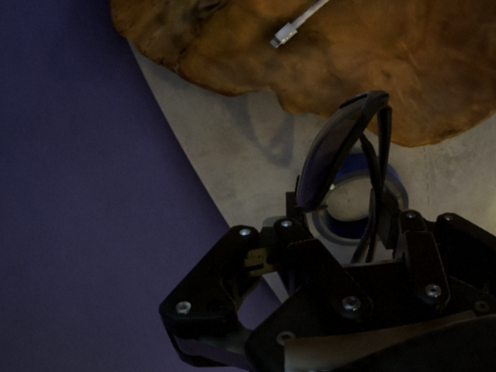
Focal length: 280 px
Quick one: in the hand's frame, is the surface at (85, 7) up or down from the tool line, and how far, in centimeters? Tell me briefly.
Move the gripper 16.0 cm up.
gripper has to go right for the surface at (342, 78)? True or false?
true
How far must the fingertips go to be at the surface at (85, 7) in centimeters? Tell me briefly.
Distance from the fingertips to the surface at (85, 7): 27.9 cm.
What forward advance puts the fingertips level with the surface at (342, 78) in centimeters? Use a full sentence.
Depth-wise, along the approach, the surface at (342, 78) lies in front of the fingers by 4.6 cm.
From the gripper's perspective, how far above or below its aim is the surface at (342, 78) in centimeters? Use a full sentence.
In the end effector frame, the vertical misalignment between the approach axis and the surface at (342, 78) is 7.6 cm up.
